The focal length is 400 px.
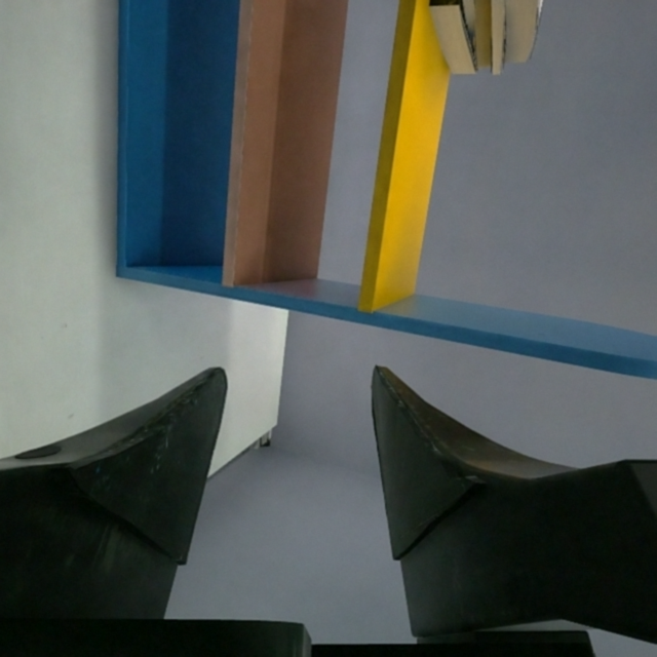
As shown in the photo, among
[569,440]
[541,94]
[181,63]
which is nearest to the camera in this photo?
[181,63]

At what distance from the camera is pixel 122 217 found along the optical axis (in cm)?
40.2

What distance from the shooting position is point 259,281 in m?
0.408

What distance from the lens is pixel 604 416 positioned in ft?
2.142

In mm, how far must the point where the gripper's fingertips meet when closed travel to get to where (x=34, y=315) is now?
320

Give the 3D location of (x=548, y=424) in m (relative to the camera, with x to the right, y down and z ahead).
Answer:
(0.377, 0.164, 0.684)

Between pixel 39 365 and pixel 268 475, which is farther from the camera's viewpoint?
pixel 268 475

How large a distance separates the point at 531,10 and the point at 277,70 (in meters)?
0.210

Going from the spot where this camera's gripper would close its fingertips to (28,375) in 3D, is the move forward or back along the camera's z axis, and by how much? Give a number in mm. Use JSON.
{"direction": "forward", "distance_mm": 209}

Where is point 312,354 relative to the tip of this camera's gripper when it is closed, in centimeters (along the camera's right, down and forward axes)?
(-2.2, 4.3, 68.5)

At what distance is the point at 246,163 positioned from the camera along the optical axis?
1.151 ft

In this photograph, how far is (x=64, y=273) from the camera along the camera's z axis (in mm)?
366

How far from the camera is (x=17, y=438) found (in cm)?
35.4

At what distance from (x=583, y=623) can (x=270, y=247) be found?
403mm

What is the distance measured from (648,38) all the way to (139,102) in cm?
68.9

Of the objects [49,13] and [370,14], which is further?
[370,14]

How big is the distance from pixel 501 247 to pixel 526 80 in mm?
258

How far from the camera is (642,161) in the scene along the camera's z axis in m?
0.589

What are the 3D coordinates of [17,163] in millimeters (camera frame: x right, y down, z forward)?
(-245, -130, 315)

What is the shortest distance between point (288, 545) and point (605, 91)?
826 mm

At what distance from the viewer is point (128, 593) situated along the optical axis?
8.6 centimetres

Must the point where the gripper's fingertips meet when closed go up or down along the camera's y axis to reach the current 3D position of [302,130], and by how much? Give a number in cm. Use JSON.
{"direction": "up", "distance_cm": 22.6}

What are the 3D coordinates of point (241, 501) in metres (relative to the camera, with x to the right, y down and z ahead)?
(-0.150, 0.300, 0.694)

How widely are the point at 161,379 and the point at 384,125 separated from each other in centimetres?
39.4

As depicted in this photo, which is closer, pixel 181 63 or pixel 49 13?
pixel 49 13

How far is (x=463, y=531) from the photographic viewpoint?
68mm

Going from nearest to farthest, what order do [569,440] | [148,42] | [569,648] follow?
[569,648] → [148,42] → [569,440]
